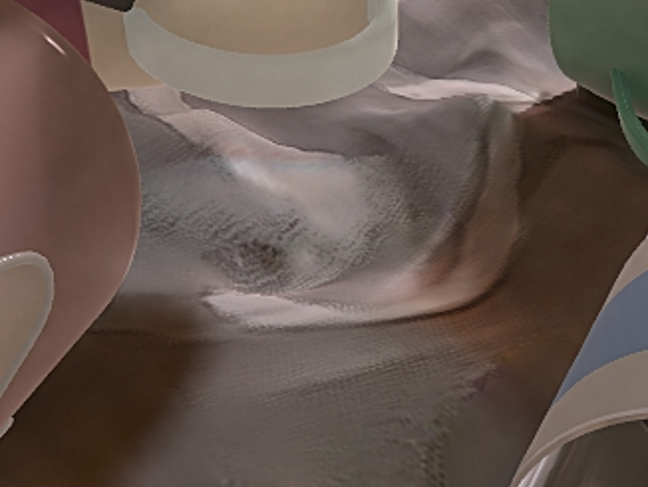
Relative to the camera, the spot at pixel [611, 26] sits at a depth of 16.7 inches.
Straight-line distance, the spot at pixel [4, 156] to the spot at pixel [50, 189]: 0.4 inches.
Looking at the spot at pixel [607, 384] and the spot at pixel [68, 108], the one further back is the spot at pixel [68, 108].
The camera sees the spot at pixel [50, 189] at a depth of 11.2 inches.
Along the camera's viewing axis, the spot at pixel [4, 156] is 10.9 inches out.
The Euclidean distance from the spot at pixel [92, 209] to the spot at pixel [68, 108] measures 0.7 inches.
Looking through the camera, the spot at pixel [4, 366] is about 10.7 inches away.
